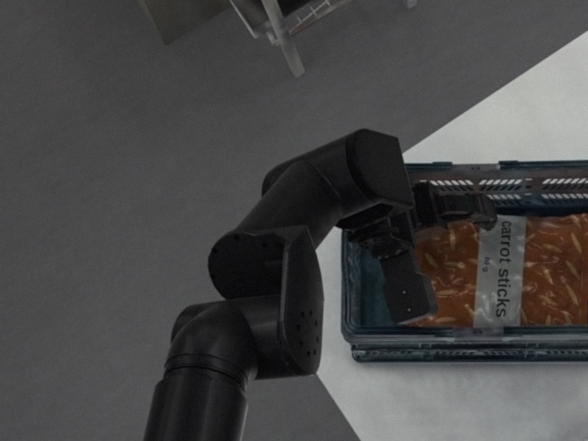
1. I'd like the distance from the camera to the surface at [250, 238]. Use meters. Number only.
1.73
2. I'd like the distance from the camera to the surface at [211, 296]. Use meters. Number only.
3.02
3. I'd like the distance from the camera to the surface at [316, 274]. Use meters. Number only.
1.71
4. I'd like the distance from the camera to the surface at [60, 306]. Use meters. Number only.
3.04
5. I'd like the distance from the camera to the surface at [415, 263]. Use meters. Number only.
2.00
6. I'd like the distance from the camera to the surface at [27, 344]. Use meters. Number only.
3.03
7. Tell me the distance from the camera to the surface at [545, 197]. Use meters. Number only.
2.23
